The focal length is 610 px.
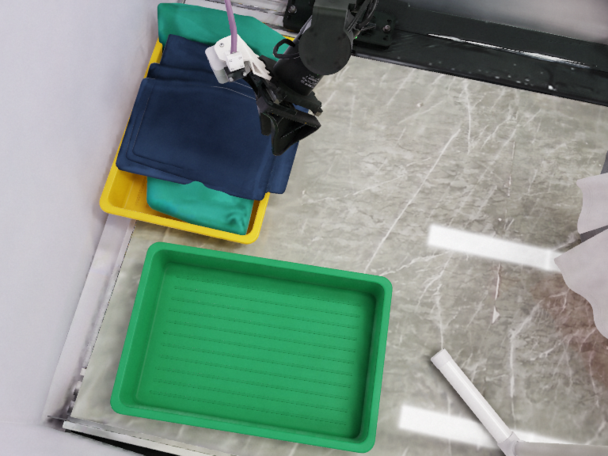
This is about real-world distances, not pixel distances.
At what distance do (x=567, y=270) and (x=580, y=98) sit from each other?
1.212ft

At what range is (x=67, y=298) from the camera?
37.57 inches

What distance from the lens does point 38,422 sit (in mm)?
929

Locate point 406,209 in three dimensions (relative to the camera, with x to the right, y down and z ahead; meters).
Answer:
(0.171, -0.031, 1.017)

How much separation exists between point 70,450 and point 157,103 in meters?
0.544

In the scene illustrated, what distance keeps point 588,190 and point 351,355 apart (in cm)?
41.4

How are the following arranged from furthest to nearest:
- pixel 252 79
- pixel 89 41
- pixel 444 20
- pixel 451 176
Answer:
1. pixel 444 20
2. pixel 451 176
3. pixel 89 41
4. pixel 252 79

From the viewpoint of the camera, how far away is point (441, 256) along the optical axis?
0.992m

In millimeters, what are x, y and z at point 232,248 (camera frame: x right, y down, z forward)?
(-116, 33, 991)

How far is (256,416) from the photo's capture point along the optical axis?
90.9 centimetres

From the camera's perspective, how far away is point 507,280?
3.219ft

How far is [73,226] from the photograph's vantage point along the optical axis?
91.9 cm

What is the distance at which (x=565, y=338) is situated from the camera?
954 millimetres

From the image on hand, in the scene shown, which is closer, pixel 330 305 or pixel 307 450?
pixel 307 450

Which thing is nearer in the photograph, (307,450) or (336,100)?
(307,450)

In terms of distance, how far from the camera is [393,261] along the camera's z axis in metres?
0.988

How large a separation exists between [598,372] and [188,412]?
0.628m
